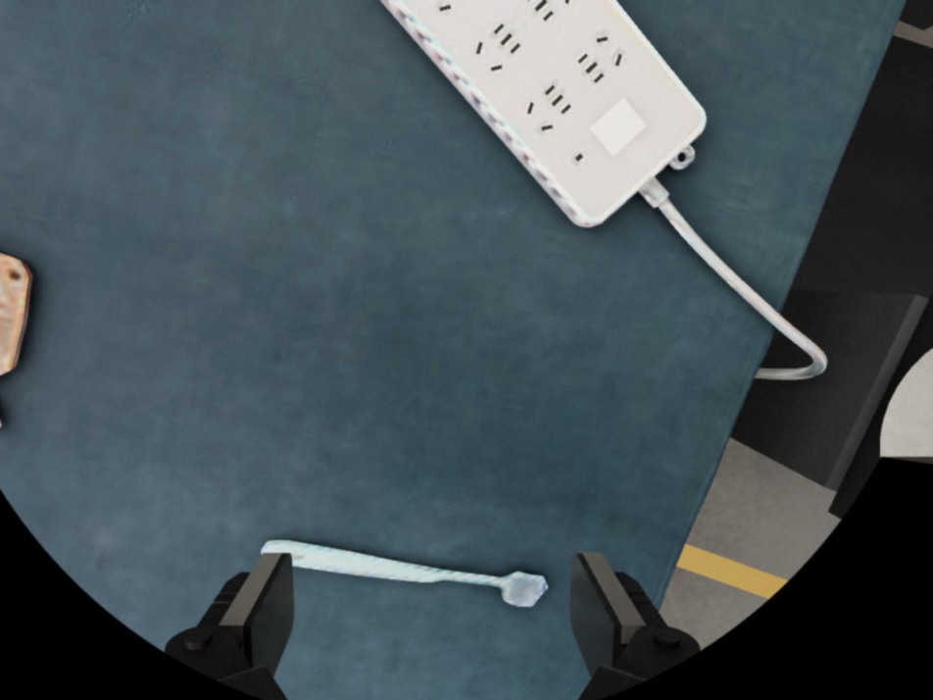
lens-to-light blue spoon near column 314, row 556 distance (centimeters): 42.9
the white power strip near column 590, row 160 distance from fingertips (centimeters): 28.6
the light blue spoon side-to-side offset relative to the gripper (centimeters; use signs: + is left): 8.0
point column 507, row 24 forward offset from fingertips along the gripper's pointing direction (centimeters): 22.7
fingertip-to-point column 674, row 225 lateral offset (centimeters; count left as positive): -15.1
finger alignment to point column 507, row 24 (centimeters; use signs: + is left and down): [-4.3, -22.1]
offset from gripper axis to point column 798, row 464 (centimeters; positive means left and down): [-27.2, 5.8]
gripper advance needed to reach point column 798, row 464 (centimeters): 29.2
